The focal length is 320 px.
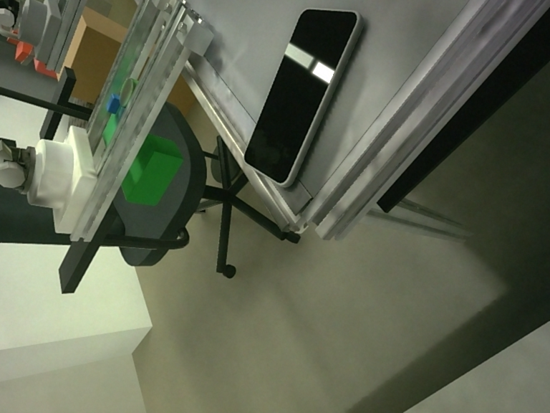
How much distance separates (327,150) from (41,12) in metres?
0.88

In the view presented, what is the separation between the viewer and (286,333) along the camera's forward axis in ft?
3.80

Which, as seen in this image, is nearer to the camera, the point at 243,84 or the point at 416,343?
the point at 243,84

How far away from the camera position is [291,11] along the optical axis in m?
0.29

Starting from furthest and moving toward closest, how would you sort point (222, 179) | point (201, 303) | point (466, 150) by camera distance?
point (201, 303)
point (222, 179)
point (466, 150)

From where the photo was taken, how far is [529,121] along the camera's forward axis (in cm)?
77.1

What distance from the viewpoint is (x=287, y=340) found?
3.775 ft

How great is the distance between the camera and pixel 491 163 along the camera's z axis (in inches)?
31.92

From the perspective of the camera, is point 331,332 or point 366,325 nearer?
point 366,325

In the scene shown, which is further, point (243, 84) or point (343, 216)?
point (243, 84)

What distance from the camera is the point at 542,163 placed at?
74.5 cm

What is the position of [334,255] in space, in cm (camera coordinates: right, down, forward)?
(19.9, 16.4, 107.0)

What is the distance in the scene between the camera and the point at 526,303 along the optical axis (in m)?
0.73

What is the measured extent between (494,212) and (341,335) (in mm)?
563

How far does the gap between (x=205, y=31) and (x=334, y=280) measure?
873mm

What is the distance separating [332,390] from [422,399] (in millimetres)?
275

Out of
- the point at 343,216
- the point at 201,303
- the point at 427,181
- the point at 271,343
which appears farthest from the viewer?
the point at 201,303

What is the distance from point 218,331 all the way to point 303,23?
1.35m

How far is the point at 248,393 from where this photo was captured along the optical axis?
4.058 feet

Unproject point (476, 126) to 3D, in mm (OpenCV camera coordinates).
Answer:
(153, -61, 244)

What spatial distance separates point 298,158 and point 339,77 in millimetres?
69

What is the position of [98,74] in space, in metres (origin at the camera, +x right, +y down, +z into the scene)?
(-0.793, -0.590, 1.441)

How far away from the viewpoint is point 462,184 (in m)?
0.85
